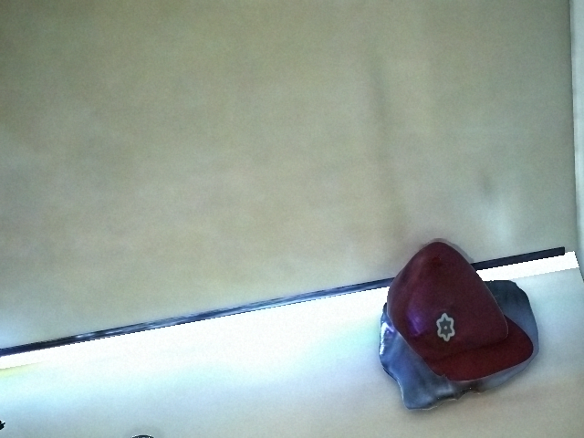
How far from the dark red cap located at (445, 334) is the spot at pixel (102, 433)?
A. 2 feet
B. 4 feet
A.
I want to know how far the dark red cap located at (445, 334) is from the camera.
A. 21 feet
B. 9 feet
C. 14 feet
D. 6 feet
B.
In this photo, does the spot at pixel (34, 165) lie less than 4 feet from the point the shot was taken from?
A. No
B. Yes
A.
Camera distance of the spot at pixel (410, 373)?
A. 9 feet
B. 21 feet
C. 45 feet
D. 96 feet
A.
